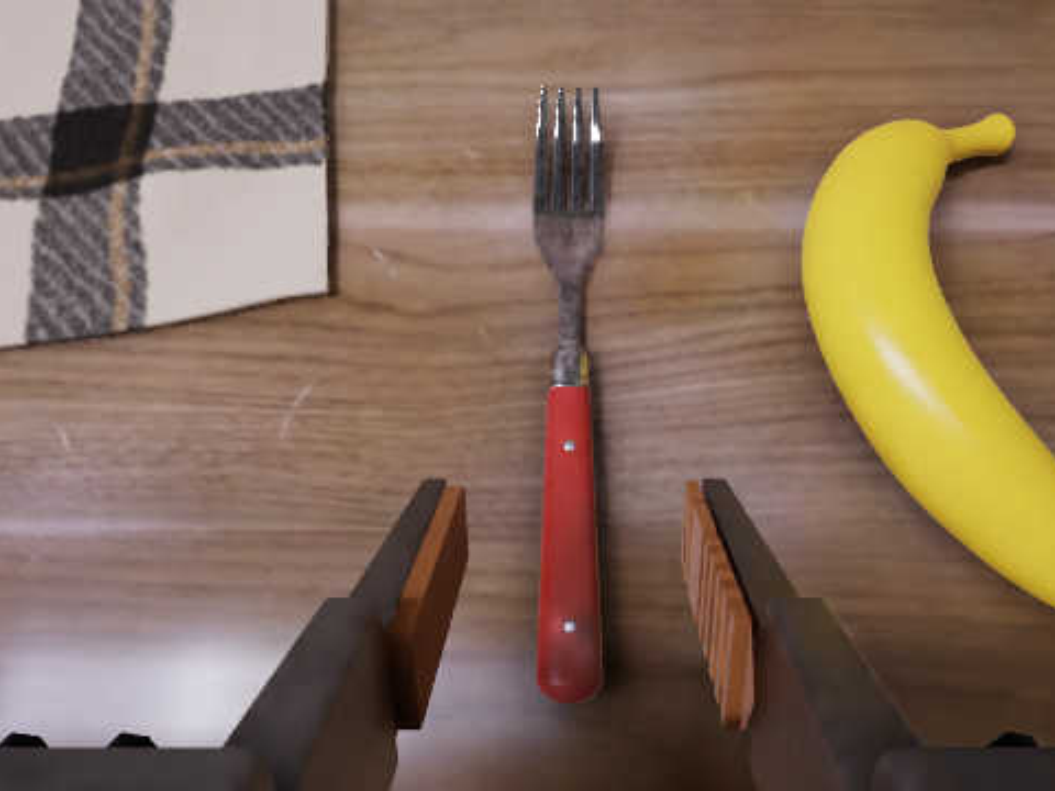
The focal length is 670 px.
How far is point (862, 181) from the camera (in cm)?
20.2
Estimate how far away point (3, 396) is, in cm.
21.1
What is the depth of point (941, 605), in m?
0.191
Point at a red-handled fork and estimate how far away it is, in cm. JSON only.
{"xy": [565, 504], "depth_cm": 18.5}
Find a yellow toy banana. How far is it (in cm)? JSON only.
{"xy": [976, 431], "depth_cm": 17.3}
